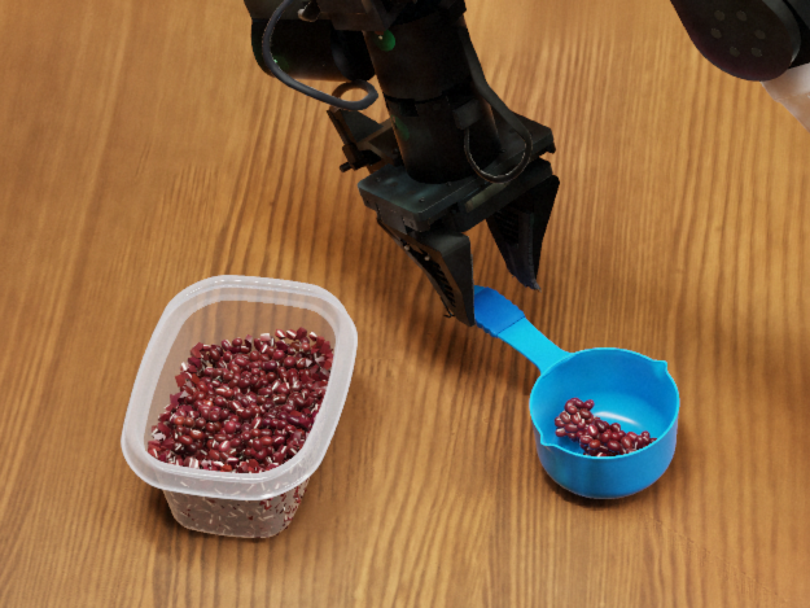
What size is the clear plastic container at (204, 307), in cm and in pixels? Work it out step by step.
Physical size ~ 15.8 cm
Opposite edges: (193, 530), (277, 278)
Size in pixels = sqrt((277 - 193)**2 + (530 - 278)**2) = 266 px
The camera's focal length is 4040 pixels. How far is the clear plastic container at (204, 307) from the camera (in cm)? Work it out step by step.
Depth = focal length * physical size / size in pixels = 4040 * 15.8 / 266 = 240.0 cm
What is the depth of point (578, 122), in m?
2.56
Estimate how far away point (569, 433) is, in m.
2.36
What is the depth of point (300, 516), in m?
2.35
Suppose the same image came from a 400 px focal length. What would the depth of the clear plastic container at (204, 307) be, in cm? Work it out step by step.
Depth = focal length * physical size / size in pixels = 400 * 15.8 / 266 = 23.8 cm
